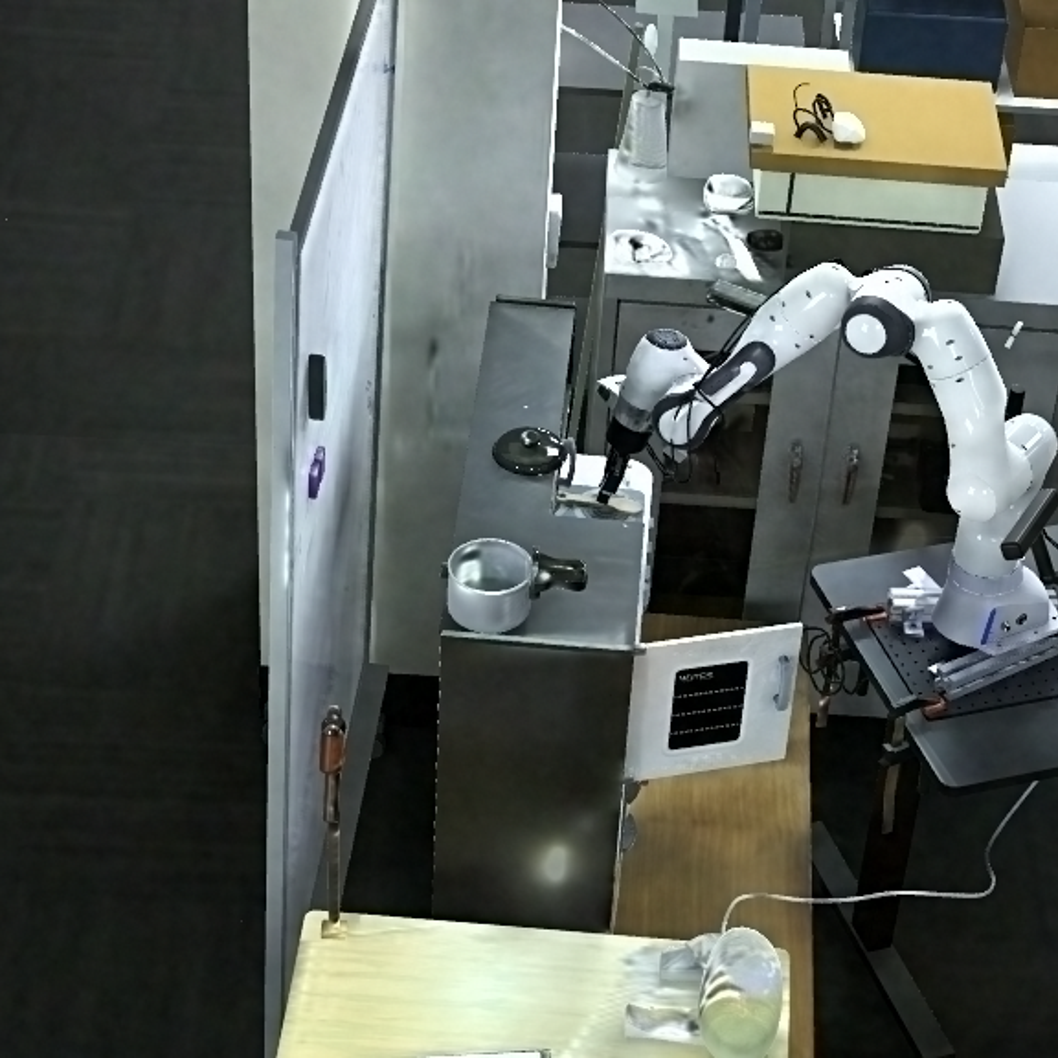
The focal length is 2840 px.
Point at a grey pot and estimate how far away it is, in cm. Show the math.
Location: (480, 586)
Edges: (448, 594), (585, 566)
Span in pixels = √((585 − 448)² + (594 − 566)²) = 140 px
Real span ≈ 20.6 cm
Depth = focal length × real span / span in pixels = 2840 × 20.6 / 140 = 417.9 cm
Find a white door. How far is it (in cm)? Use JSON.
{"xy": [702, 702], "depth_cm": 434.1}
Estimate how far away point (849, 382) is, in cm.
545.5
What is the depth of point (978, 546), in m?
4.77
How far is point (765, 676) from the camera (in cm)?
434.7
